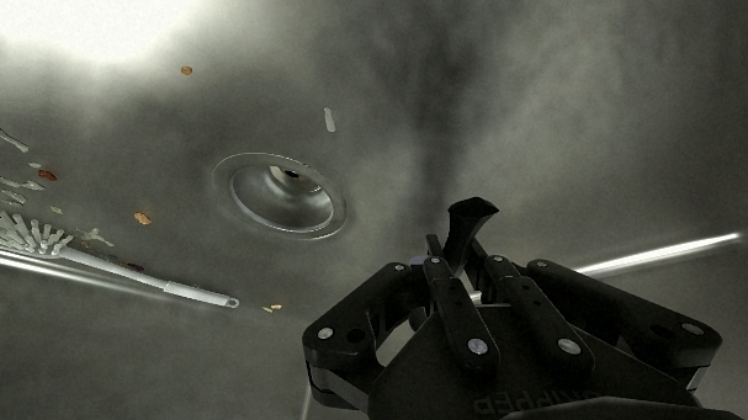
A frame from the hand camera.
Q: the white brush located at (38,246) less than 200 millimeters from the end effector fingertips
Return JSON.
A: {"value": false}
